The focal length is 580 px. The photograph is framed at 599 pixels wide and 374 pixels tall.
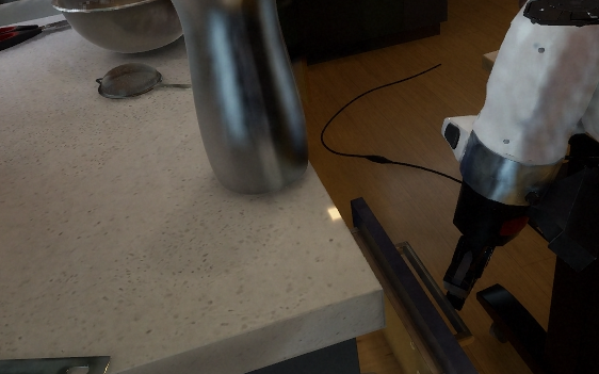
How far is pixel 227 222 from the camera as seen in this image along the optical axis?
44.6cm

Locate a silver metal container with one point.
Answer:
[252,122]

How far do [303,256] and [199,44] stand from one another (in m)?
0.163

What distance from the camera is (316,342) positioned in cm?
37.2

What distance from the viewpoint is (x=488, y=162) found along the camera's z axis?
0.521 metres

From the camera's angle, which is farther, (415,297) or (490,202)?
(415,297)

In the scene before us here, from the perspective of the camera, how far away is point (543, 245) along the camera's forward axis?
167.8cm

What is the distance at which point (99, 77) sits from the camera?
29.00 inches

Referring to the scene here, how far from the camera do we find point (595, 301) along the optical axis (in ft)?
3.094

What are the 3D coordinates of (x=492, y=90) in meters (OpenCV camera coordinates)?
(0.168, -0.084, 0.501)

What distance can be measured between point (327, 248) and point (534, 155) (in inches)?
8.70

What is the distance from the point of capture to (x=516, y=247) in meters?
1.687

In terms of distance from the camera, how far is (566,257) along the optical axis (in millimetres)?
505

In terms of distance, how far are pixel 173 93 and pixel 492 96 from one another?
35.0cm

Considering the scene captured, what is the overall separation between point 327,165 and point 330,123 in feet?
1.104

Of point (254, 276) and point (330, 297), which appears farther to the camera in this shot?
point (254, 276)

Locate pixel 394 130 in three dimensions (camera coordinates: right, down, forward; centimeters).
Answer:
(38.7, -22.9, 235.4)

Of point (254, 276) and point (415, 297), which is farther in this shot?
point (415, 297)

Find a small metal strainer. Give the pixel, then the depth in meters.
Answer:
(138, 77), 0.673 meters
